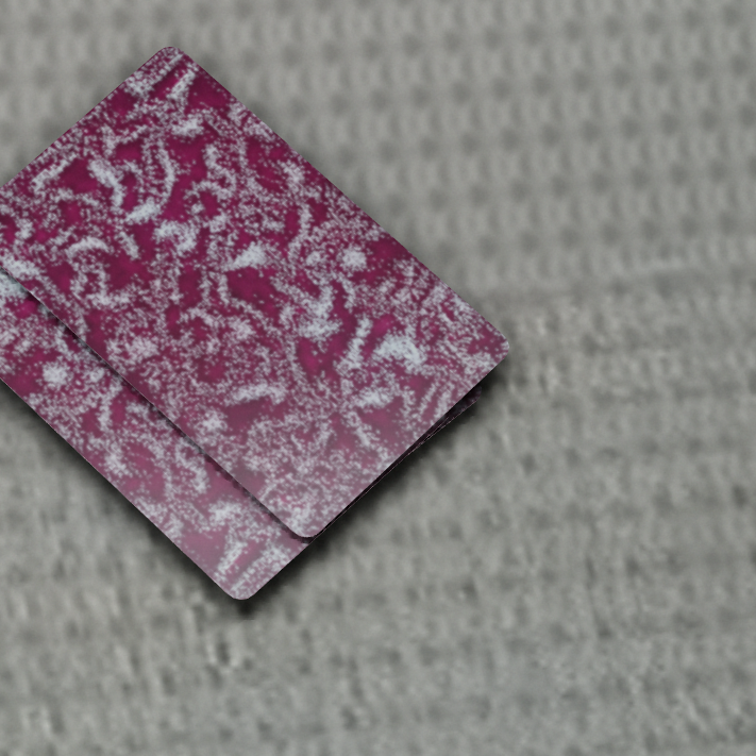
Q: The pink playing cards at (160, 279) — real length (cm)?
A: 8.6
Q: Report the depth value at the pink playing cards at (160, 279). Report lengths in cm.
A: 91.3
